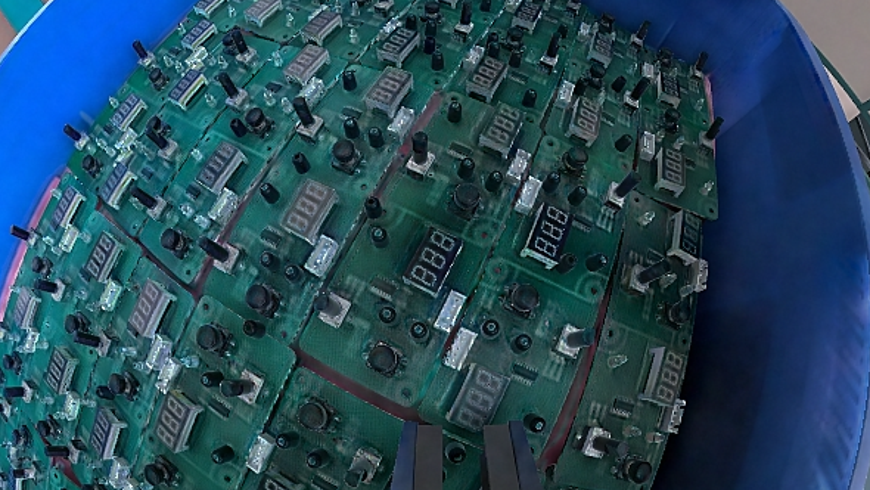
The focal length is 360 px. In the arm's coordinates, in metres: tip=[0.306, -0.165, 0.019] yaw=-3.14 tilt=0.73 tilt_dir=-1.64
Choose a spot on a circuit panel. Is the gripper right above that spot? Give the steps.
Circuit panel: pixel (357, 25)
Where the gripper would land: (454, 434)
Error right in the image ~ -0.057 m
Error up in the image ~ 0.214 m
Image right, in the arm's axes = (cos(yaw), sin(yaw)) = (cos(-3.14), sin(-3.14)) = (-1.000, -0.002)
Image up, in the arm's axes = (-sin(yaw), cos(yaw)) = (0.002, -1.000)
Move = error right * image right + error up * image up = -0.057 * (-1.000, -0.002) + 0.214 * (0.002, -1.000) = (0.057, -0.214) m
Goal = tip + move = (0.306, -0.165) + (0.057, -0.214) = (0.363, -0.379) m
Distance to move = sqrt(0.057**2 + (-0.214)**2) = 0.221 m
Lined up (within 0.02 m)? 0.221 >= 0.02, so no
